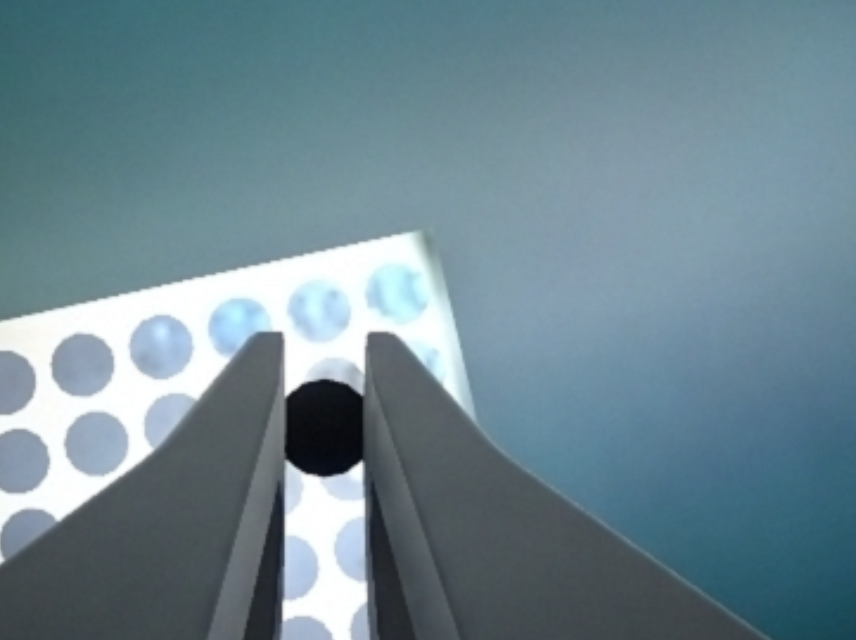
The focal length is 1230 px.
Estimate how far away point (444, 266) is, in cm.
19.3
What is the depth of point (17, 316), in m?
0.194
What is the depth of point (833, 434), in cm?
18.9
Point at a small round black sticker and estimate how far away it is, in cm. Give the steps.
Position in the image: (330, 444)
Endpoints: (323, 379), (323, 478)
Apparent size = 478 − 379 = 99 px
Physical size ≈ 1.0 cm
Depth = focal length × physical size / apparent size = 1230 × 1.0 / 99 = 12.4 cm
